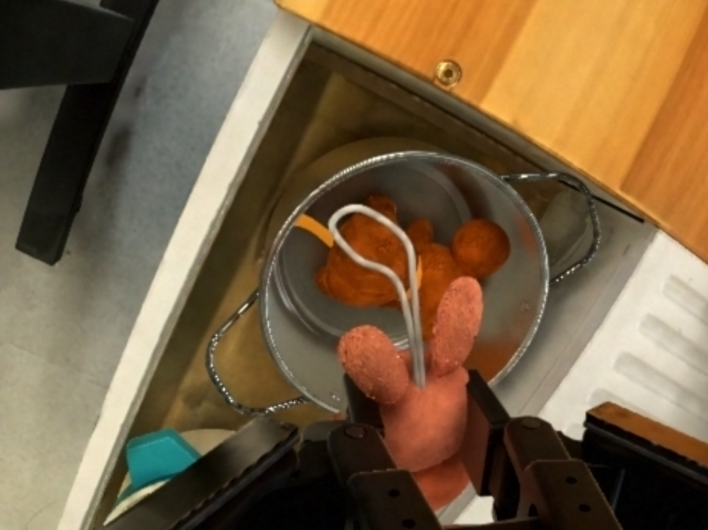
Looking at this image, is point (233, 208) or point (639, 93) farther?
point (233, 208)

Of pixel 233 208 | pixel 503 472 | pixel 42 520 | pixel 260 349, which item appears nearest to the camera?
pixel 503 472

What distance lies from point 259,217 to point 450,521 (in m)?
0.170

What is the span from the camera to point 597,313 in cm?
22.8

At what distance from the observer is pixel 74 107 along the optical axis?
618 millimetres

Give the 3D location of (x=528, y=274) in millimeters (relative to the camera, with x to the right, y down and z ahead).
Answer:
(78, 4, 261)

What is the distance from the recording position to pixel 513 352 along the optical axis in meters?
0.262

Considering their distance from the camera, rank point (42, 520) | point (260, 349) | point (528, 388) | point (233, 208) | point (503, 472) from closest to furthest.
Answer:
1. point (503, 472)
2. point (528, 388)
3. point (233, 208)
4. point (260, 349)
5. point (42, 520)

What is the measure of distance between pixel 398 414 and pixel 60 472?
0.959 meters

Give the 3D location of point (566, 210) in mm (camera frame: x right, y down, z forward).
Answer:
(108, -28, 290)

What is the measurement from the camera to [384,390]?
141 mm

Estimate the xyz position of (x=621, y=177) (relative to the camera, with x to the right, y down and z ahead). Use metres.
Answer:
(0.099, -0.032, 0.205)

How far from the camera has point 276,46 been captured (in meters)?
0.196

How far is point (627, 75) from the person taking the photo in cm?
19.3

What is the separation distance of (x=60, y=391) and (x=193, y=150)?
444 millimetres

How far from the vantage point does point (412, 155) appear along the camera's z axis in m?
0.219

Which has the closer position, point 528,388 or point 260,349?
point 528,388

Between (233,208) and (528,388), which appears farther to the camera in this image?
(233,208)

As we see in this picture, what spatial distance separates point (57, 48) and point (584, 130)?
1.371 ft

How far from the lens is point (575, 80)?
193mm

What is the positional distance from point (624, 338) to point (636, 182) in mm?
63

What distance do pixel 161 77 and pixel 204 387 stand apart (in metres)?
0.538

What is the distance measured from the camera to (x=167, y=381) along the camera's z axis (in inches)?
12.21
